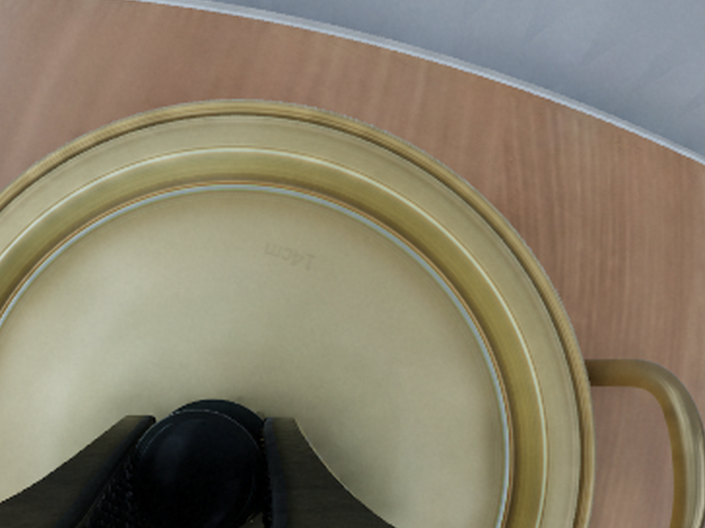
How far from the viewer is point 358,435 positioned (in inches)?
4.79

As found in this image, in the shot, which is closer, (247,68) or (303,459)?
(303,459)

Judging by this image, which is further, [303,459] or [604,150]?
[604,150]

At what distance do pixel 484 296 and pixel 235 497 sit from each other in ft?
0.244

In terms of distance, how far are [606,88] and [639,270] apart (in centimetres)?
7.3

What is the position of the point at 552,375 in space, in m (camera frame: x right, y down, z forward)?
(0.046, 0.024, 0.132)

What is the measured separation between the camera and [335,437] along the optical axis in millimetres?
121

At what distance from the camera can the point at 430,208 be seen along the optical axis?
0.139 meters

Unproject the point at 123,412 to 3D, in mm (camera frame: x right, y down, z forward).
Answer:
(-48, 31, 117)

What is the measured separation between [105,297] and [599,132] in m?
0.203

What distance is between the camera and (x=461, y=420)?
13.0cm

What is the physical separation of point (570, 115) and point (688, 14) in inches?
2.83

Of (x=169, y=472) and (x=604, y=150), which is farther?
(x=604, y=150)

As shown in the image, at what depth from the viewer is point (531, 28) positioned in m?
0.207

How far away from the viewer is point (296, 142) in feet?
0.458

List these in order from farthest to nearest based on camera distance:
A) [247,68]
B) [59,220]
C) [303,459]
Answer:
[247,68] > [59,220] > [303,459]

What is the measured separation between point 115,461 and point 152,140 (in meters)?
0.080

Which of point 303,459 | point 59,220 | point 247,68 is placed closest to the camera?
point 303,459

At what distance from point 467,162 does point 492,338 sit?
102 mm

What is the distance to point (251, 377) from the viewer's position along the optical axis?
122mm

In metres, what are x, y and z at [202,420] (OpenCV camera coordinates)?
(-0.024, 0.026, 0.095)

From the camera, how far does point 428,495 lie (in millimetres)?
123

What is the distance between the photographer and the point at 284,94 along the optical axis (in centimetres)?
22.3
